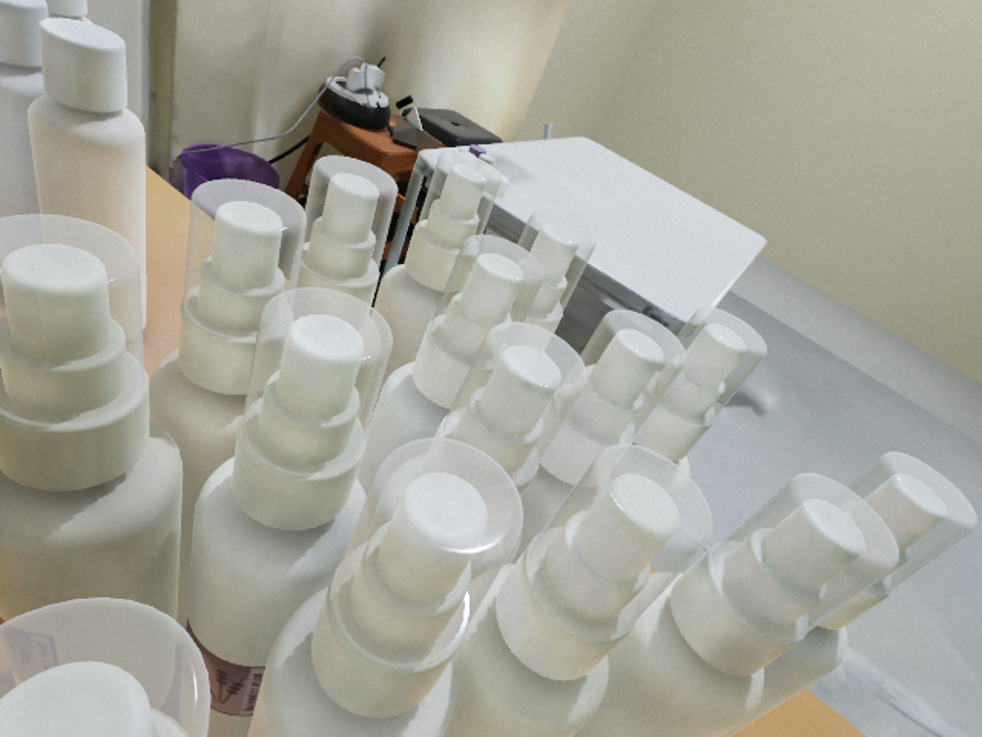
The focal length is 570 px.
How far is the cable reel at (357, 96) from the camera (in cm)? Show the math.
True span: about 15.8 cm
Edges: (349, 124), (368, 64)
Span in pixels = sqrt((368 - 349)^2 + (124 - 64)^2) = 63 px
Distance from the camera = focal length * true span / span in pixels = 570 * 15.8 / 63 = 143.0 cm
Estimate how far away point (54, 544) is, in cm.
10.1
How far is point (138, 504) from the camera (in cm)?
11.0
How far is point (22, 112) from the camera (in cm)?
22.6
